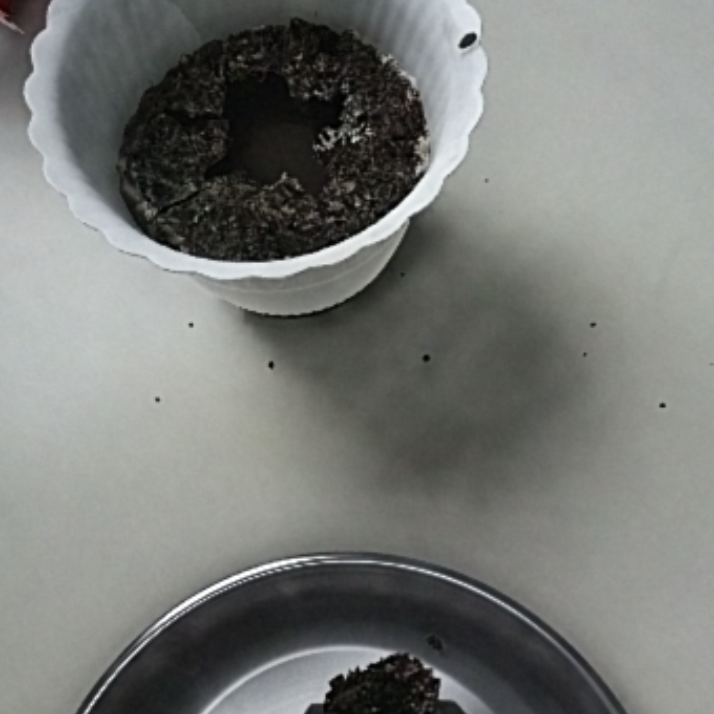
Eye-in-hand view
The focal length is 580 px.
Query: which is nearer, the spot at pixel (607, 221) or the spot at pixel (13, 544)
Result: The spot at pixel (13, 544)
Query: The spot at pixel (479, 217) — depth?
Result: 24.9 centimetres
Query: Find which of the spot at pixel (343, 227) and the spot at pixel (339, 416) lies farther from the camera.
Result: The spot at pixel (339, 416)
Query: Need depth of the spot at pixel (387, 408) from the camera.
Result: 22.3 centimetres
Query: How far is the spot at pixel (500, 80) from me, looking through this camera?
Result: 27.1 centimetres
